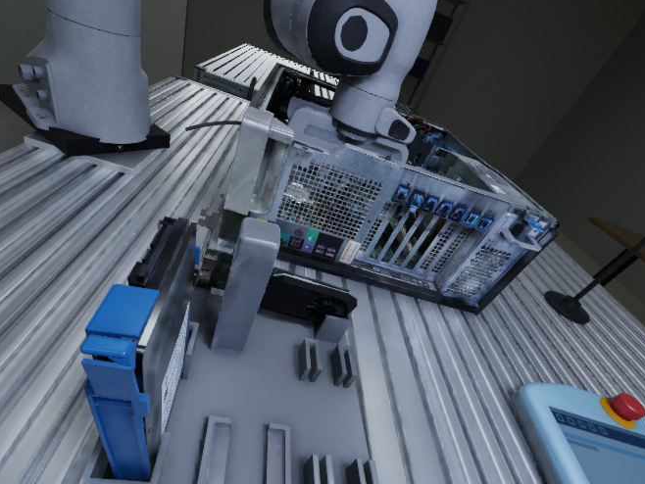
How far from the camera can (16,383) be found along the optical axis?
211mm

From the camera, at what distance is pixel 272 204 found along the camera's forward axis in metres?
0.42

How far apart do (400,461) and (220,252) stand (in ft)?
0.81

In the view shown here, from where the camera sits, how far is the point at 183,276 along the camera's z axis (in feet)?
0.53

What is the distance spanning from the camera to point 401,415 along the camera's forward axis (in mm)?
315

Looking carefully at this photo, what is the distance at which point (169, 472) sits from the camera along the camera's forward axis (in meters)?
0.19

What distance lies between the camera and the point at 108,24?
432 mm

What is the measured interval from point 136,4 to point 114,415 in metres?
0.53

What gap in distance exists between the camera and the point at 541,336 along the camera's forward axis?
54.4 centimetres

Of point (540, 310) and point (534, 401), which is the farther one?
point (540, 310)

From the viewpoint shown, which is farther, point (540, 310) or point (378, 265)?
point (540, 310)

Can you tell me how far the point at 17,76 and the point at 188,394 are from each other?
1546 mm

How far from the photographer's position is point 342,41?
15.49 inches

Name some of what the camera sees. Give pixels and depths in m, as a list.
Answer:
- grey parts holder (298, 425): 0.257 m
- hard drive (132, 414): 0.124 m
- open grey computer case (480, 210): 0.439 m
- expansion card (280, 287): 0.301 m

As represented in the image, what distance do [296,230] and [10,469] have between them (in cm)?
35.1

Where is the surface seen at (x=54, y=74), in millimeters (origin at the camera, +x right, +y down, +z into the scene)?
(-363, -217, 435)

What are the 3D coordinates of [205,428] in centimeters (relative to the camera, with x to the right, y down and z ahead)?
(-9.2, 14.7, 22.7)

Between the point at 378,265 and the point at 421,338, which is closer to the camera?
the point at 421,338
